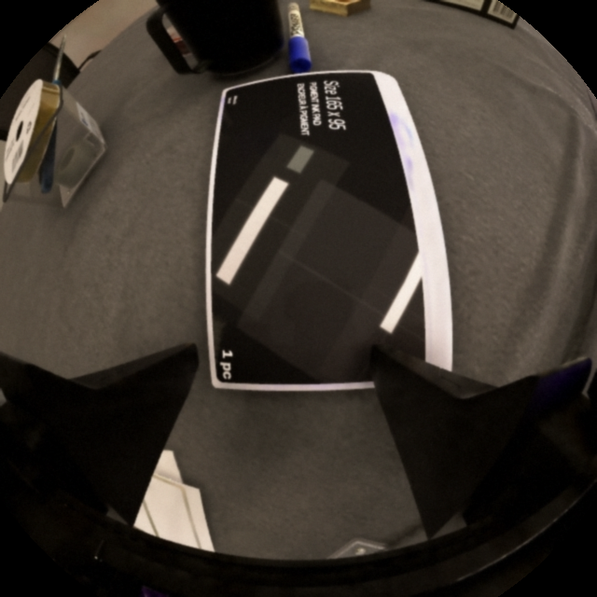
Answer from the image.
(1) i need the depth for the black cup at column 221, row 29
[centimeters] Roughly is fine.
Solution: 9 centimeters
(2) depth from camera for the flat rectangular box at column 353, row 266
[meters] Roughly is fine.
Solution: 0.11 meters
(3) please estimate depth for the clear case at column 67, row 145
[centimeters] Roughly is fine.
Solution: 11 centimeters
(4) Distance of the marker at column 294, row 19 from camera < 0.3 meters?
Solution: yep
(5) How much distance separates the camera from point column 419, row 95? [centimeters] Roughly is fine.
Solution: 12 centimeters
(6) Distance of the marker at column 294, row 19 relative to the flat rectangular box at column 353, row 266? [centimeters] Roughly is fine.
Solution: 26 centimeters
